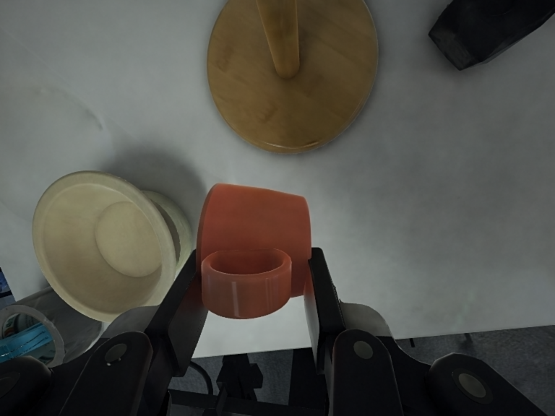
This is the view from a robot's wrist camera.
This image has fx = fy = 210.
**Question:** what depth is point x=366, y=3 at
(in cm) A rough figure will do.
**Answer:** 20

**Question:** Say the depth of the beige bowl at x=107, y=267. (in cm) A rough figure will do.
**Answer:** 25

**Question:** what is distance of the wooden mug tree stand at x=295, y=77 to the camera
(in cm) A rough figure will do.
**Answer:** 20

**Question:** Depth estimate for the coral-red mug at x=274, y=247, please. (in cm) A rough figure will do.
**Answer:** 8

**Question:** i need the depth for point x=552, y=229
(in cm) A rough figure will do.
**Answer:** 21

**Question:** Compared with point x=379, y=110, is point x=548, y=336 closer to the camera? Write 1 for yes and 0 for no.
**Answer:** 0

